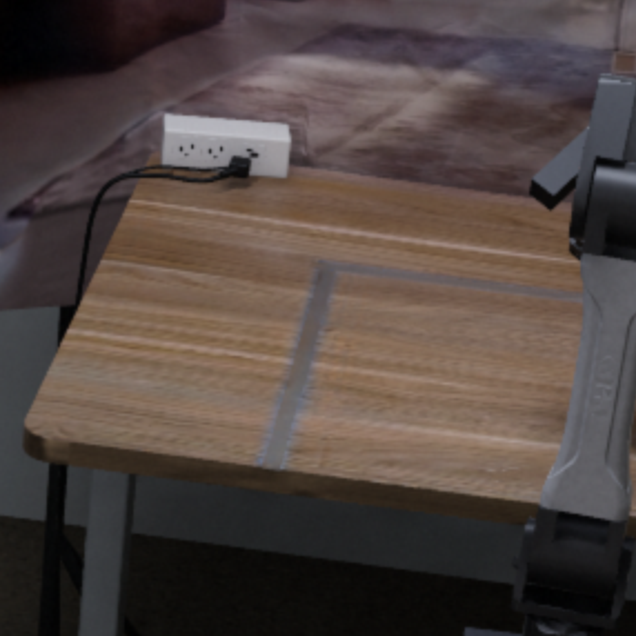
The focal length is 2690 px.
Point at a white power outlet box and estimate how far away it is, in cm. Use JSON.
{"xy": [241, 150], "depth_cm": 289.9}
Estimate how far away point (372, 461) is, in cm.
233.8
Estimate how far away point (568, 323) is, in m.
2.673
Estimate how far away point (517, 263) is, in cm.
279.7
